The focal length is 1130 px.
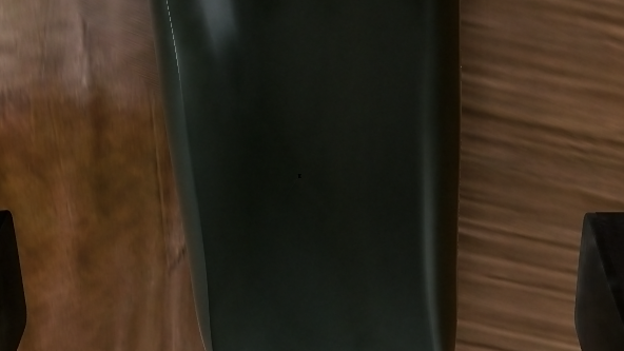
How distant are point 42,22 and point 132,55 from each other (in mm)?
21

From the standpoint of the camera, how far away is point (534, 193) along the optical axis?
10.62 inches

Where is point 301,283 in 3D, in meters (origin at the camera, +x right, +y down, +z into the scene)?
(-0.002, 0.023, 0.246)

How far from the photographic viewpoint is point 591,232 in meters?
0.162

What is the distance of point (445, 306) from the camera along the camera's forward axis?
256mm

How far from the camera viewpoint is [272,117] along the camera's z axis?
8.70 inches

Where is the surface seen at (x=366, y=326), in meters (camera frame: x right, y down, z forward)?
(0.012, 0.033, 0.253)

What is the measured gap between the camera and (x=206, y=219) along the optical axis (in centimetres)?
24.6

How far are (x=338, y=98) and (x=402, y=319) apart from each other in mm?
61

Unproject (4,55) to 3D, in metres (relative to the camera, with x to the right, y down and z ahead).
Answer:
(-0.070, -0.027, 0.258)

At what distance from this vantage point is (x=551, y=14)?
0.239m

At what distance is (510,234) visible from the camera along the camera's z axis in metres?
0.279

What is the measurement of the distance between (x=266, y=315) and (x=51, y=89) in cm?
7.2

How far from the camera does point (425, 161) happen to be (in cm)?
22.7

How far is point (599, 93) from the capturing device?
25.0 cm
